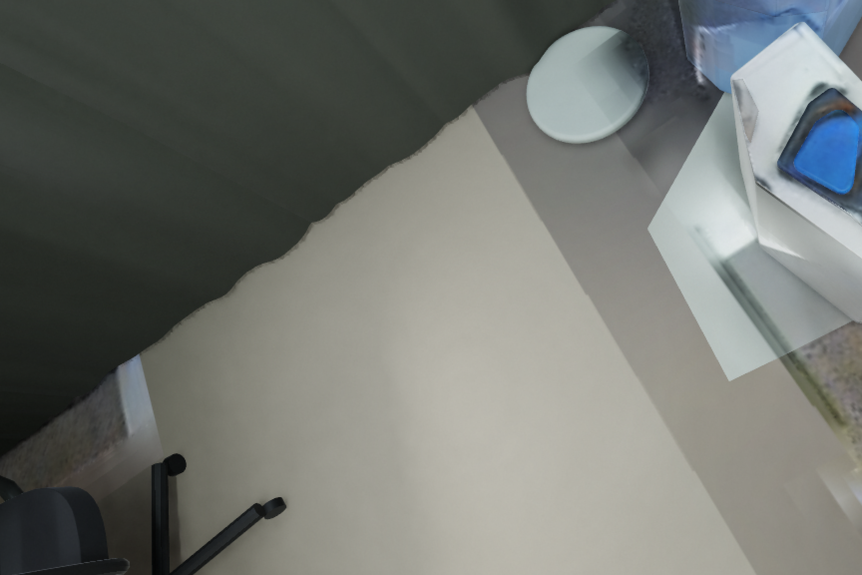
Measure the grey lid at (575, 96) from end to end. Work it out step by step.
Actual size ≈ 29.8 cm
Edge pixels: (542, 130), (634, 38)
Size in pixels = √((634 - 542)² + (130 - 38)²) = 130 px
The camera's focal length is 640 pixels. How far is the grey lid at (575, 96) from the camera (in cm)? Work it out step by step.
Distance from the camera = focal length × actual size / size in pixels = 640 × 29.8 / 130 = 146.7 cm
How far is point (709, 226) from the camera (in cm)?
135.7
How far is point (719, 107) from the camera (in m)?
1.409
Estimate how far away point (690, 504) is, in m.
1.245
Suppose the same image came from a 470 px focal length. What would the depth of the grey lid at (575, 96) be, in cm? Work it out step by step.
Distance from the camera = focal length × actual size / size in pixels = 470 × 29.8 / 130 = 107.7 cm
